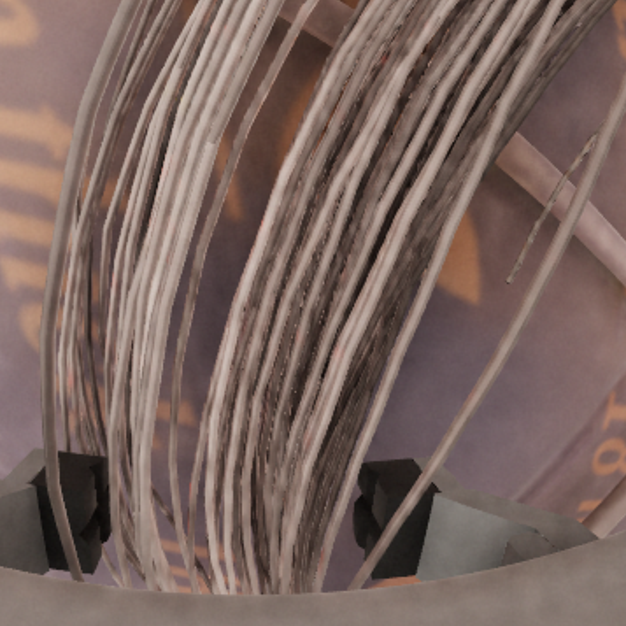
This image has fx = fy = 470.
Operator: What's the 3D distance the spot at 407,28 to the spot at 32,18?
Robot: 0.081 m
Operator: Compute the depth of the wire coil seen at 337,234 in camera coordinates.
Robot: 0.064 m
Operator: What depth does the camera see the spot at 21,528 at?
Robot: 0.059 m
Operator: In this picture, how far from the camera is the spot at 32,18?
Robot: 0.075 m
